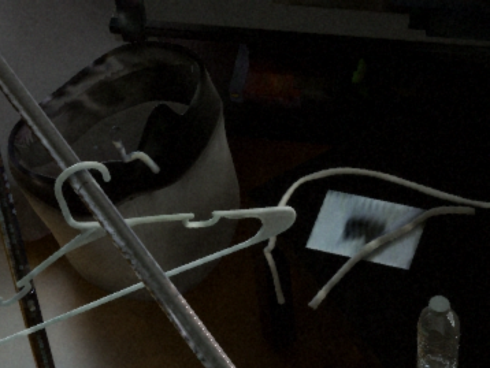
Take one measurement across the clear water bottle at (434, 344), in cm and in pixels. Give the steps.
Actual span ≈ 6.3 cm
Endpoints: (417, 344), (458, 344)
Span in the image = 458 - 417 = 41 px
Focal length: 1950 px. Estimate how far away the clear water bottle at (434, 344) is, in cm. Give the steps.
Distance = focal length × actual span / span in the image = 1950 × 6.3 / 41 = 299.6 cm
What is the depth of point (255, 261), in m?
3.541
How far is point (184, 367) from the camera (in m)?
3.723
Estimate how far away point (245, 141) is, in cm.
402.8
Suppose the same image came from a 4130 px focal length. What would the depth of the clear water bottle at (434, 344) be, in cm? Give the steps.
Distance = focal length × actual span / span in the image = 4130 × 6.3 / 41 = 634.6 cm
